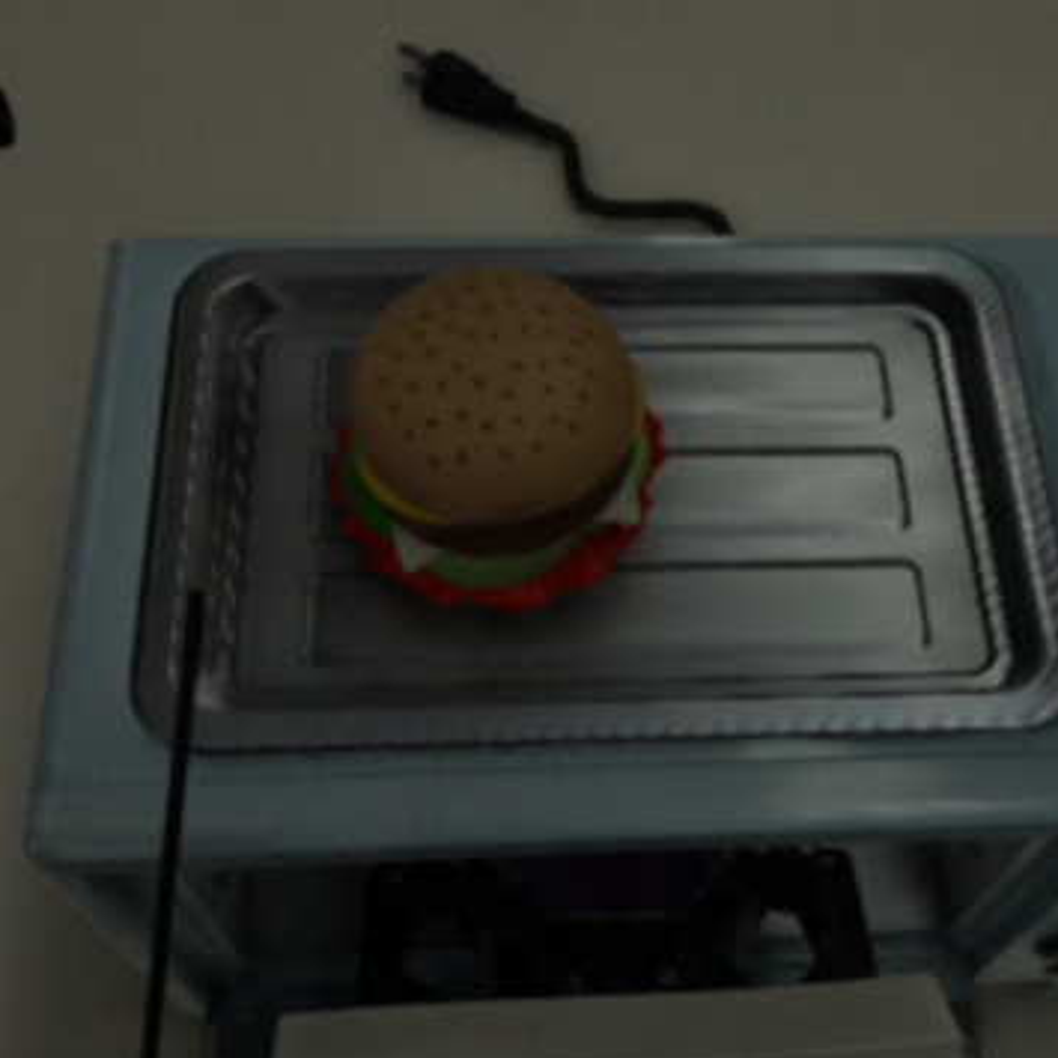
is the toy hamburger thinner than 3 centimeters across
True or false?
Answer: False
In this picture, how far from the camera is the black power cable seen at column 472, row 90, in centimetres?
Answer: 69.6 centimeters
